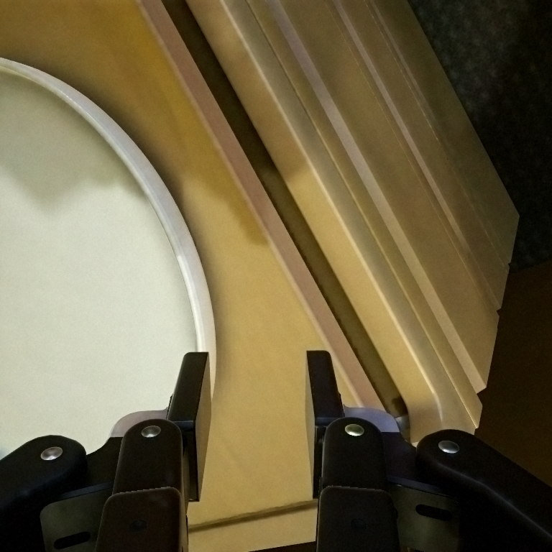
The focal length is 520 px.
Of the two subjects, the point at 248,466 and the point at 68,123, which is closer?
the point at 68,123

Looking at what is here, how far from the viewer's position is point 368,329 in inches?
10.05

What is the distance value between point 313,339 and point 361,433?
126 millimetres

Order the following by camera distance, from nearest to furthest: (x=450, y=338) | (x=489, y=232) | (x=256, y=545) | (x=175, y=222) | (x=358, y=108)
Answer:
1. (x=175, y=222)
2. (x=256, y=545)
3. (x=450, y=338)
4. (x=358, y=108)
5. (x=489, y=232)

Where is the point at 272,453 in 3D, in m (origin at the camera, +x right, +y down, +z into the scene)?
(-0.002, 0.089, 0.261)

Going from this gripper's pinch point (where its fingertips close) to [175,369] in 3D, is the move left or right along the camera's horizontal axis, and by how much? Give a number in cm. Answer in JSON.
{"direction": "left", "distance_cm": 4.6}

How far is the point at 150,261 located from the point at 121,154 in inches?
2.10

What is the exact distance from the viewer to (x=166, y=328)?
25.8 cm

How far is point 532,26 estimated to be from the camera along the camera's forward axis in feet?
2.539

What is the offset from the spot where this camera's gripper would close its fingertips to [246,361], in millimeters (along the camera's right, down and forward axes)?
(-9, 11, 98)

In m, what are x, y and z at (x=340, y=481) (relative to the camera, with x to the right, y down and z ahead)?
(0.011, 0.036, 0.092)

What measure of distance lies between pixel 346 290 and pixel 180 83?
12.1 centimetres

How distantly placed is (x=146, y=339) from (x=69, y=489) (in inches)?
6.72

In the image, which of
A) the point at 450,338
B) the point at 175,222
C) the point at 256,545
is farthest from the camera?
the point at 450,338

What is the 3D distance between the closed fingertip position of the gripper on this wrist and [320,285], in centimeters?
12.1

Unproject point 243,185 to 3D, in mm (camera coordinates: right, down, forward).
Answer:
(-14, -39, 226)

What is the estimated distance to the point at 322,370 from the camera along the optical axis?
0.136 metres

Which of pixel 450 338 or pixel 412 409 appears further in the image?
pixel 450 338

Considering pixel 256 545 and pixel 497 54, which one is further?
pixel 497 54

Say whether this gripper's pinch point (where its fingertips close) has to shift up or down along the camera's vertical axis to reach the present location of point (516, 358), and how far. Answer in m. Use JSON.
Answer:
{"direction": "down", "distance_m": 0.053}

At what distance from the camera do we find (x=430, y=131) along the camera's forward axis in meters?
0.500

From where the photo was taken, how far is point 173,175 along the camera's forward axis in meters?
0.238

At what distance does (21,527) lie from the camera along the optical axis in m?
0.104

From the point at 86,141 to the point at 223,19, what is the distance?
85mm

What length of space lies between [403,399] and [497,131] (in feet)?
2.324

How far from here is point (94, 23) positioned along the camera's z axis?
23.3 centimetres

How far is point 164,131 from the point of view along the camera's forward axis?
0.234 meters
